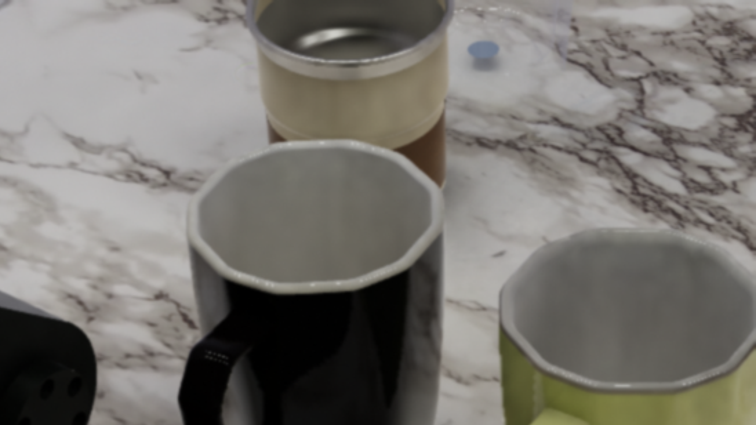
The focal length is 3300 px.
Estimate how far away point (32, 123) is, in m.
1.337
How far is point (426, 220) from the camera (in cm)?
109.4
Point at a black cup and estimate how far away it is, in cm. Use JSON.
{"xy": [282, 279], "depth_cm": 113.7}
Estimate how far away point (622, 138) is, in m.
1.300
